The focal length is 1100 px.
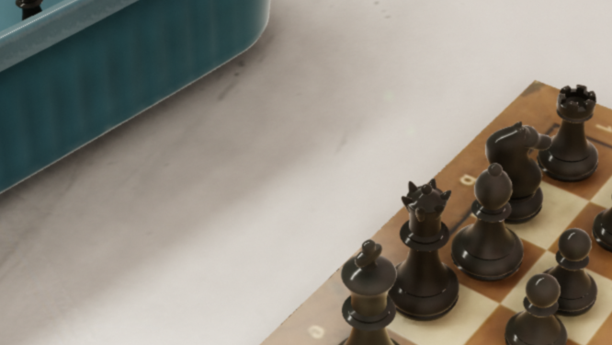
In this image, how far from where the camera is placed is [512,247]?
0.305 meters

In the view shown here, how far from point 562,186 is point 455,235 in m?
0.043

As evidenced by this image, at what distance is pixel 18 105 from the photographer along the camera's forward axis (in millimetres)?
341

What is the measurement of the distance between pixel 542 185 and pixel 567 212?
1.3cm

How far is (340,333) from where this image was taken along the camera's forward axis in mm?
294

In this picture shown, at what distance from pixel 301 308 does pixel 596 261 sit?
84 millimetres

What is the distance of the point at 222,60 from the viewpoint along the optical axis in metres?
0.408

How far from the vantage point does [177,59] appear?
387 mm

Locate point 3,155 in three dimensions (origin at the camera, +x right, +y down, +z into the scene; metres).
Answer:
(-0.097, -0.006, 0.350)

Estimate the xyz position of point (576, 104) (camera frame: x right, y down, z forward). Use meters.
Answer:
(0.078, -0.020, 0.321)

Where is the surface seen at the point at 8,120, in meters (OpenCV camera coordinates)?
(-0.093, -0.016, 0.341)

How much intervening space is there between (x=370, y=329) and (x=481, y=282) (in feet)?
0.181

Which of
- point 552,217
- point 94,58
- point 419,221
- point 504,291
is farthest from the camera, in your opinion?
point 94,58

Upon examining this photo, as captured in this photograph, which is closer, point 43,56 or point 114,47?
point 43,56

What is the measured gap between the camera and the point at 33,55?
33.2 cm

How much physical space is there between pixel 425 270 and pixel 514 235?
3.5 centimetres

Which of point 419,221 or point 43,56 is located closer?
point 419,221

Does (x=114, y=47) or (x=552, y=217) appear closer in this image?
(x=552, y=217)

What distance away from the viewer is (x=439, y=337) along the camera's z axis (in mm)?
292

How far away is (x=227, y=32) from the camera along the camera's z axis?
400 millimetres

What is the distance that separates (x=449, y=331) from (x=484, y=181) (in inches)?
1.61

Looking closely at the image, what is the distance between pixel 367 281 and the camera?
0.255 m

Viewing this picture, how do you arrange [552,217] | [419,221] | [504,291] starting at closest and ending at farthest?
[419,221] → [504,291] → [552,217]
